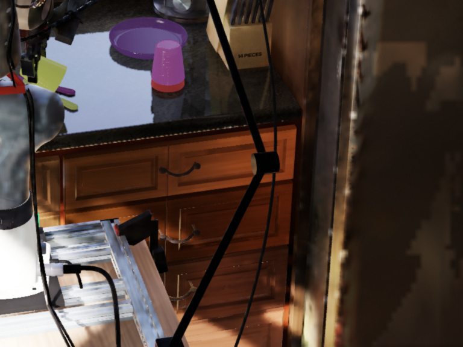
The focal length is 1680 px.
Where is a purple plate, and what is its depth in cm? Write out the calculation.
Pixel: (135, 35)
Edges: (109, 38), (187, 38)
Size in pixels = 187 - 109 = 78 px
True size: about 18.5 cm
Distance = focal length * true size / size in pixels = 1680 * 18.5 / 78 = 398.5 cm
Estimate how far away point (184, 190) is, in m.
3.78
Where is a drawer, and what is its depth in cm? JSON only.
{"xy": [201, 158], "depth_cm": 375.5}
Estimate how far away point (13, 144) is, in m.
3.15
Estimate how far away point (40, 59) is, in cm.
363.7
